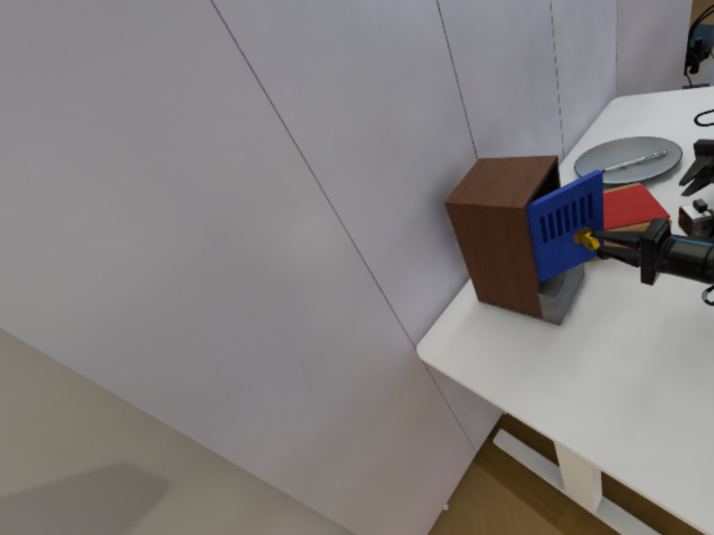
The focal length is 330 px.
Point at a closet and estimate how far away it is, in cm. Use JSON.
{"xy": [541, 240], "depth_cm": 60.7}
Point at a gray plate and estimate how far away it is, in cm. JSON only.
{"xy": [632, 150], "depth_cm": 95.4}
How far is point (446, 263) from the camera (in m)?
0.83
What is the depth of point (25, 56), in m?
0.33
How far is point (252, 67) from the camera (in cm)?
45.3
